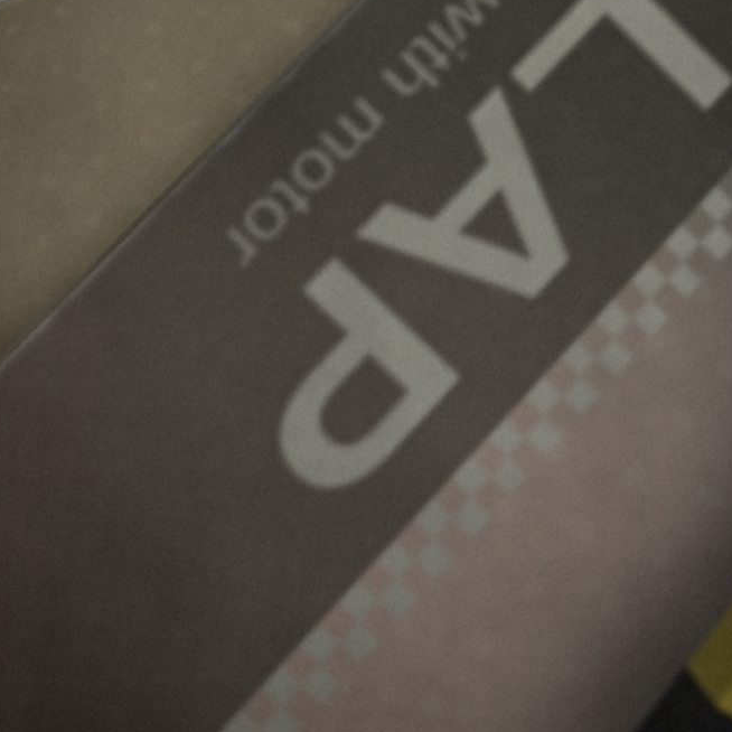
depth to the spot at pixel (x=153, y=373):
80 mm
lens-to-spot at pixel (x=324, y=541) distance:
81 mm
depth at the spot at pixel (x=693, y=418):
84 mm
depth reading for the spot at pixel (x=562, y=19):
84 mm
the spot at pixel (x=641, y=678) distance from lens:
84 mm
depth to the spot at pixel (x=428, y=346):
82 mm
